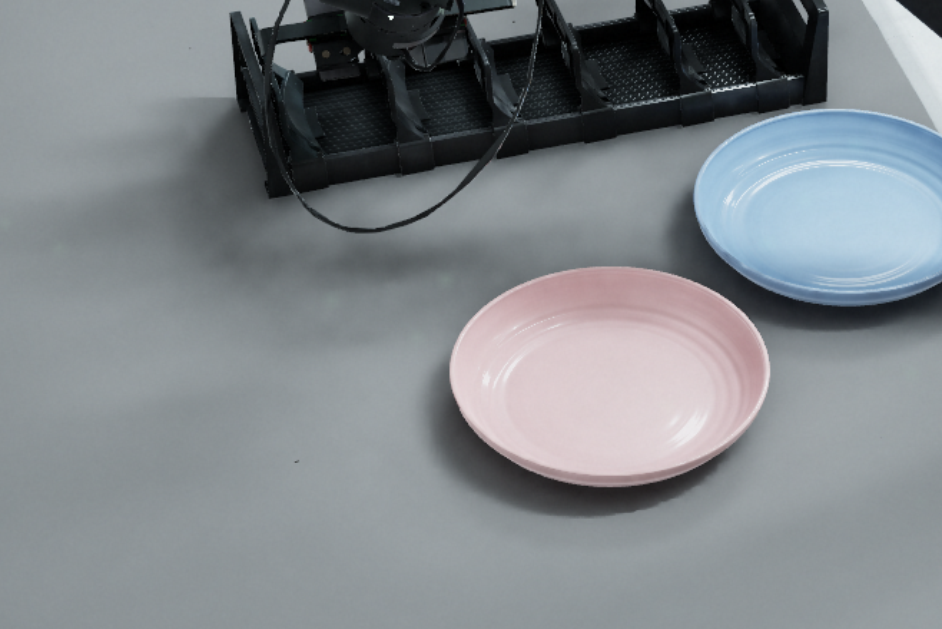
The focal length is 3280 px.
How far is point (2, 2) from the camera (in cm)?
242.7
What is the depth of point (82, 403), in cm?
207.1
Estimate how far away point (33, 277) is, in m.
2.172
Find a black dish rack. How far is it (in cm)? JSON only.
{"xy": [603, 102], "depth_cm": 226.3}
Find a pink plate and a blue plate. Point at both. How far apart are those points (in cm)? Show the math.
Pink plate: at (639, 403), depth ≈ 204.7 cm
Blue plate: at (835, 225), depth ≈ 218.0 cm
Gap in the image plane ≈ 17.6 cm
Depth gap = 218.0 - 204.7 = 13.3 cm
Straight-line distance = sqrt(gap in the image plane^2 + depth gap^2) = sqrt(17.6^2 + 13.3^2) = 22.1 cm
